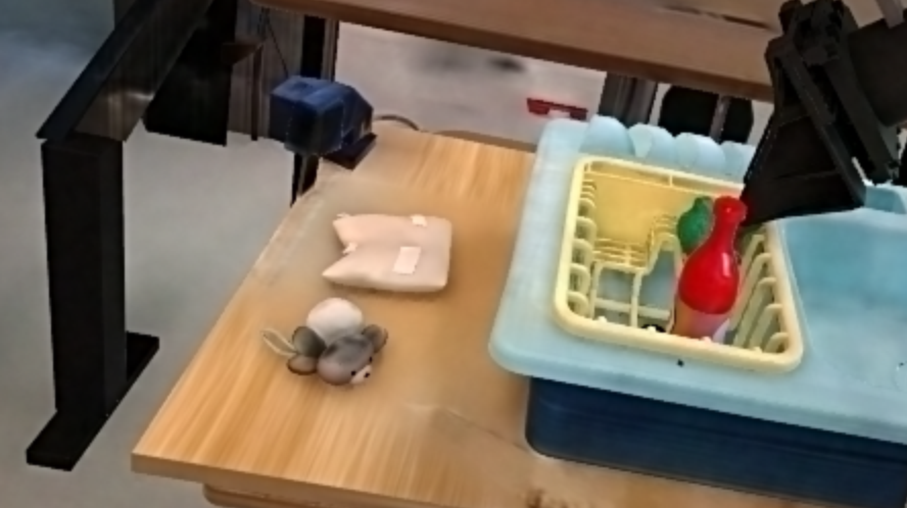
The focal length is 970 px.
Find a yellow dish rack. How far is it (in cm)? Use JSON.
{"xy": [628, 192], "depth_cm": 61.9}
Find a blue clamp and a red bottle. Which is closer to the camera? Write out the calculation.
Blue clamp: at (309, 107), depth ≈ 66.4 cm
Red bottle: at (707, 311), depth ≈ 50.7 cm
Depths: 50.7 < 66.4
Closer to the camera: red bottle
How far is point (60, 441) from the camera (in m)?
1.290
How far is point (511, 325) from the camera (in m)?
0.474
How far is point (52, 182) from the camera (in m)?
1.187
